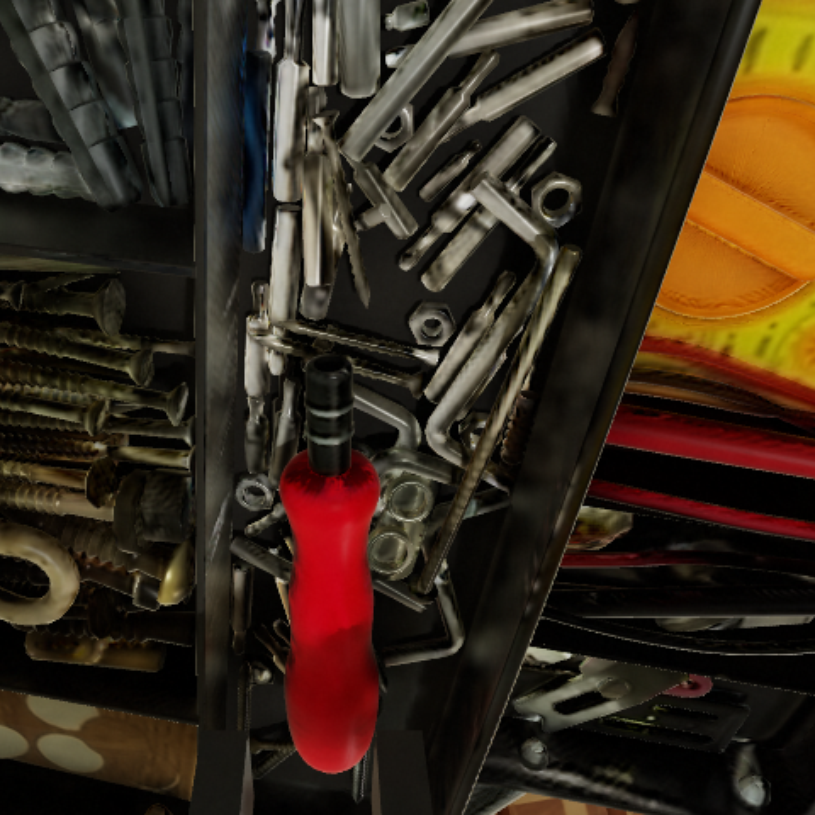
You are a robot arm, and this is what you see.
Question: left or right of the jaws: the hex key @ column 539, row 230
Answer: From what I can see, right.

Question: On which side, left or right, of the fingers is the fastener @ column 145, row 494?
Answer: Left, no doubt.

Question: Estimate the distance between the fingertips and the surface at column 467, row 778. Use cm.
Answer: Looks like 4.5 centimetres.

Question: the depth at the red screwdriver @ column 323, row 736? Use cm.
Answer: 14.2 centimetres.

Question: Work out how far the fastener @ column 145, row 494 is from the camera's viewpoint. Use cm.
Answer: Approximately 12.4 centimetres.

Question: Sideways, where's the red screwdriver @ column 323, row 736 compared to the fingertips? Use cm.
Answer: My estimate is 0.2 centimetres right.

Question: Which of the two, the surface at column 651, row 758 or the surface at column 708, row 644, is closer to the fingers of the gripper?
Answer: That would be the surface at column 708, row 644.

